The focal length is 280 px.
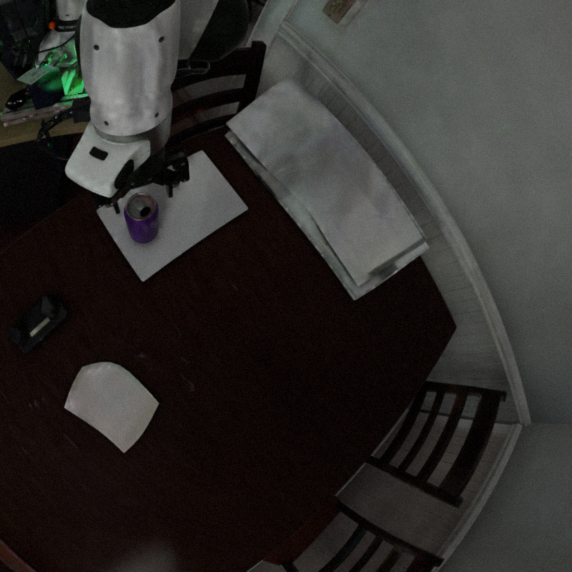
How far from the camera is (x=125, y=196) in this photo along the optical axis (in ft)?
1.764

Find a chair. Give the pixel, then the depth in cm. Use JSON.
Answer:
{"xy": [456, 484], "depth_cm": 62.0}

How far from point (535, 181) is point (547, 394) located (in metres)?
0.811

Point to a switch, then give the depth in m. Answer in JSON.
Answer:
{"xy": [347, 14], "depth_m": 0.506}

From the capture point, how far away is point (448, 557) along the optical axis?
558 mm

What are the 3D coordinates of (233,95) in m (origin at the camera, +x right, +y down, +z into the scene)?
(-0.146, -0.532, 0.658)

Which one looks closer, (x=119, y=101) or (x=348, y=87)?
(x=119, y=101)

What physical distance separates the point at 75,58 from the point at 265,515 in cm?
131.4

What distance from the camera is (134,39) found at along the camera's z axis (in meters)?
0.120

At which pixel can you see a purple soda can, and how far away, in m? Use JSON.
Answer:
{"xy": [141, 203], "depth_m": 0.439}

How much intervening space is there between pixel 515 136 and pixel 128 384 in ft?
3.363

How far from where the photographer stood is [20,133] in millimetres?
423

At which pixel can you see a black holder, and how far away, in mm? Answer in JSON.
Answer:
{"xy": [56, 311], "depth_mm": 432}

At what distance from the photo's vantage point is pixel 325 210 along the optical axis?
67.4 cm

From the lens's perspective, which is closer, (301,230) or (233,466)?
(233,466)

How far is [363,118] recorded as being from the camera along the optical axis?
29.02 inches

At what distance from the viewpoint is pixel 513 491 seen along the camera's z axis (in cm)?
62.3

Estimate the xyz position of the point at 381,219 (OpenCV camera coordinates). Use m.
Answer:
(0.231, -0.162, 0.647)

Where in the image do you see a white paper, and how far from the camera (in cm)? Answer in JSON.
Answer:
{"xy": [123, 415], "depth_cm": 46.5}

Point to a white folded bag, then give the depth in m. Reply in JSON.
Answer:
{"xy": [279, 133], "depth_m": 0.634}

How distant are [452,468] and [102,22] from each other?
3.833 feet

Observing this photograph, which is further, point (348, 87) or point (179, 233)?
point (348, 87)

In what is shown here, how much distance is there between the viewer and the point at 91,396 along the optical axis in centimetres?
44.3
